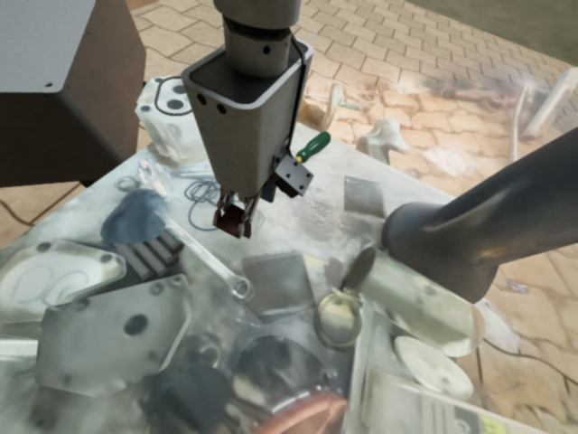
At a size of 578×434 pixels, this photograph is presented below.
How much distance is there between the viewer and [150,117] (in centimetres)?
26.5

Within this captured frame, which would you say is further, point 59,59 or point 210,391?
point 59,59

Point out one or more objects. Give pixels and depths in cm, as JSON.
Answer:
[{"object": "dark grey cover plate", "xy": [91, 337], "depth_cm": 19.4}, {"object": "short steel gear shaft", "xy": [160, 183], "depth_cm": 29.3}, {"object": "green grey metal cylinder", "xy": [414, 299], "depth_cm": 21.7}, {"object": "dark grey emery paper", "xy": [272, 276], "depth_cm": 27.2}]

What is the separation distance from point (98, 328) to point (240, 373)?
0.157 m

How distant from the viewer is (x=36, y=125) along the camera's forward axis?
0.309 m

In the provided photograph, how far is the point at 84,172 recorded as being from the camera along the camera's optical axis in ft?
1.335

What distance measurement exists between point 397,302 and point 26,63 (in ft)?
2.078

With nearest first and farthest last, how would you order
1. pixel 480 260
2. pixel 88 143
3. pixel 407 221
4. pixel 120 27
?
pixel 480 260
pixel 407 221
pixel 88 143
pixel 120 27

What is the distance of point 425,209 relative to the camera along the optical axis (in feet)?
1.014

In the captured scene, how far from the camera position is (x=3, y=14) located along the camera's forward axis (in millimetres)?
341

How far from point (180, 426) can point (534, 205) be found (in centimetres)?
39.9

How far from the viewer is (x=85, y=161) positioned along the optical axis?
38.5cm

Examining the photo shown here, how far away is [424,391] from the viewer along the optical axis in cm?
21.0

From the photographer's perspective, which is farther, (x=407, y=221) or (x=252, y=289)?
(x=407, y=221)

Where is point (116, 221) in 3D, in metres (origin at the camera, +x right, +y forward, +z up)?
(-0.223, 0.248, -0.006)

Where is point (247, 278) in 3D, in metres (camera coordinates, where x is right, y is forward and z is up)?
(-0.057, 0.265, -0.086)

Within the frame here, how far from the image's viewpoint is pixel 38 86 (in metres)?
0.280

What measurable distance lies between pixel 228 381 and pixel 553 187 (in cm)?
36.2
